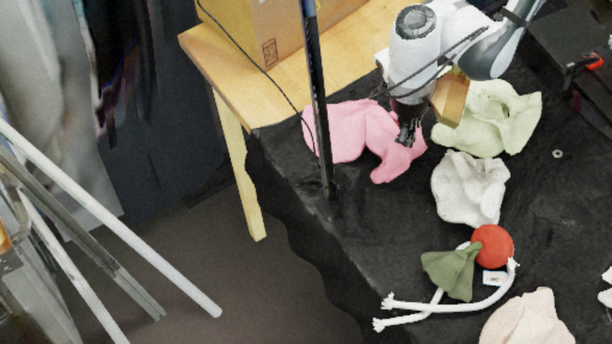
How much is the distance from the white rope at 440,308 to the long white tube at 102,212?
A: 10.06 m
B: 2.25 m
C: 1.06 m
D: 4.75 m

C

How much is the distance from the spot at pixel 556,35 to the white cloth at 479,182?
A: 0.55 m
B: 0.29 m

A

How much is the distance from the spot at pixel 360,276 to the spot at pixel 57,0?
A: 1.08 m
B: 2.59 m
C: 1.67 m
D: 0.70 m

A

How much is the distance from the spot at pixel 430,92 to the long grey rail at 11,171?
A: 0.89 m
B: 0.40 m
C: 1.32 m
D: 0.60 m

A

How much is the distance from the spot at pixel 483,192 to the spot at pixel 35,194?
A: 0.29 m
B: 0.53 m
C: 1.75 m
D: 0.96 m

D

